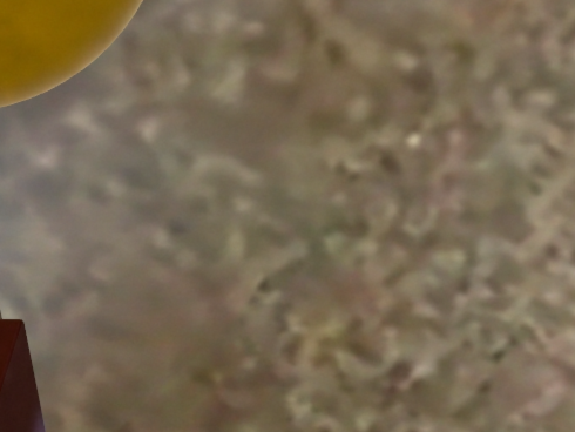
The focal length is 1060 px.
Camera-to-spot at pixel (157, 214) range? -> 0.249m from the camera.
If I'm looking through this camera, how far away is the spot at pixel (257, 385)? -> Estimated at 0.264m.
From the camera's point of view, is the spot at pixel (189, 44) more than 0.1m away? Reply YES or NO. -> YES
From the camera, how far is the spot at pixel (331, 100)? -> Its depth is about 0.240m.
